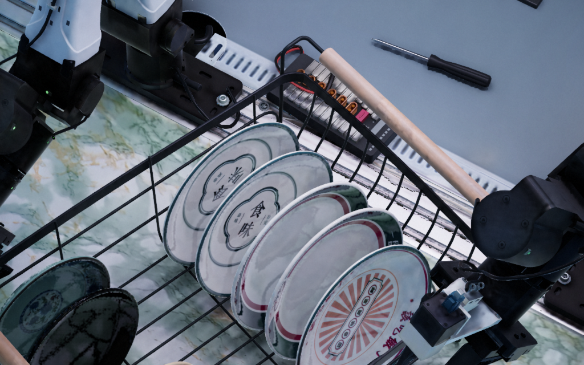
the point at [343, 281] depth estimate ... 5.3 feet
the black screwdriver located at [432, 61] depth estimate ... 6.4 feet
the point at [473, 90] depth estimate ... 6.4 feet
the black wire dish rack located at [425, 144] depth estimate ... 5.4 feet
